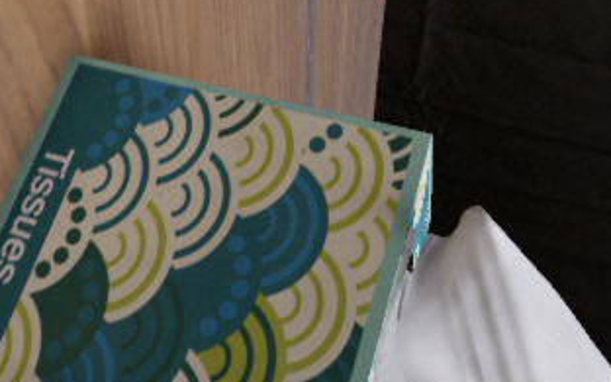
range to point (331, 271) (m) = 0.180
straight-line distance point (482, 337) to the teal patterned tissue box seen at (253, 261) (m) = 0.068
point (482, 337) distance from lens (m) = 0.176
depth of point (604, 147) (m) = 0.739
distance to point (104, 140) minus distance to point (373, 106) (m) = -0.604
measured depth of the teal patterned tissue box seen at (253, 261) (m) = 0.185
